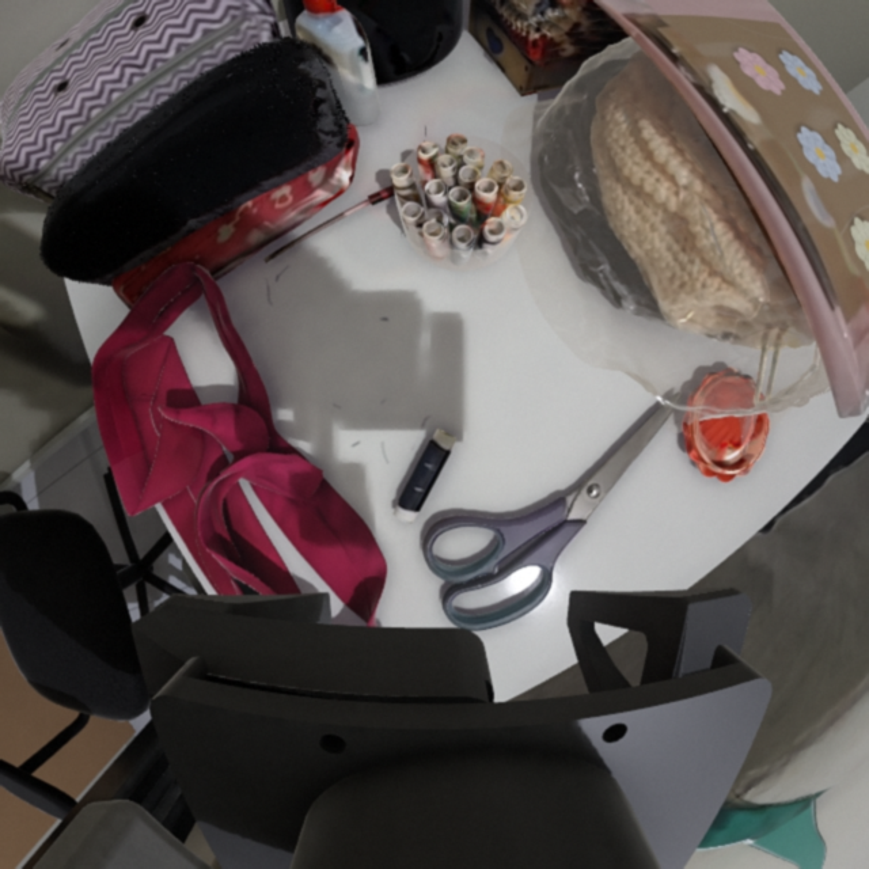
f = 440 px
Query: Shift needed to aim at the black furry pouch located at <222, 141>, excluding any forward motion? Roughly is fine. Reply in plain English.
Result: In its own frame, the gripper should go toward the black furry pouch located at <222, 141> by 0.12m left and 0.22m up.
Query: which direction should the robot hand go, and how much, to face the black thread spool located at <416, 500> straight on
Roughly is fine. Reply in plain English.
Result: In its own frame, the gripper should go toward the black thread spool located at <416, 500> by 0.02m left and 0.02m up.
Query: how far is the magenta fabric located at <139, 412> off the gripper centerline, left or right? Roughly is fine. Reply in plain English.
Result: The lateral move that lines the hand up with the magenta fabric located at <139, 412> is 0.23m left.
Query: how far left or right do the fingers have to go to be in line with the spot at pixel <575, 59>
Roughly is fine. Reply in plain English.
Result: Compared with the fingertips, the spot at pixel <575, 59> sits off to the side by 0.10m right.
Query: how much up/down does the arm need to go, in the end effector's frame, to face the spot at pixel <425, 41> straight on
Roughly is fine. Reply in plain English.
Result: The end-effector-frame vertical offset from the gripper line to the spot at pixel <425, 41> comes out to 0.33m up.
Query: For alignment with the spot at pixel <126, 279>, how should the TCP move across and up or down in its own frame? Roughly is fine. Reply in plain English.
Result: For a straight-on approach to the spot at pixel <126, 279>, shift the end effector 0.21m left and 0.16m up.
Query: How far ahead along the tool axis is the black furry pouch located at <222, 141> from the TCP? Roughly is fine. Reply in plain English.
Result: The axial distance from the jaws to the black furry pouch located at <222, 141> is 0.04m.
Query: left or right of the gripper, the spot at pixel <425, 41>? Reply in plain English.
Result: To reach the spot at pixel <425, 41>, the hand has to go left.
